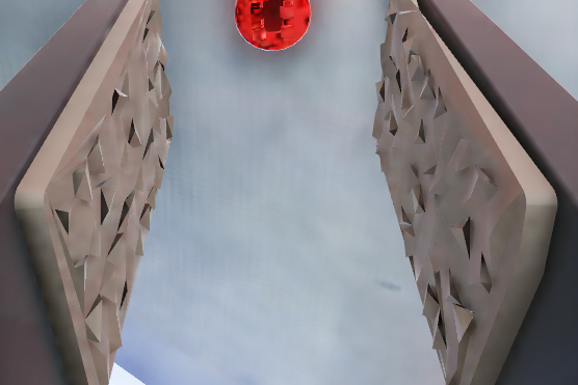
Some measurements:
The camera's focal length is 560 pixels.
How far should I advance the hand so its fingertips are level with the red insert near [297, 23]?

1.9 cm.

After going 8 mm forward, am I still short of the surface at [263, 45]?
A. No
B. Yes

B. Yes

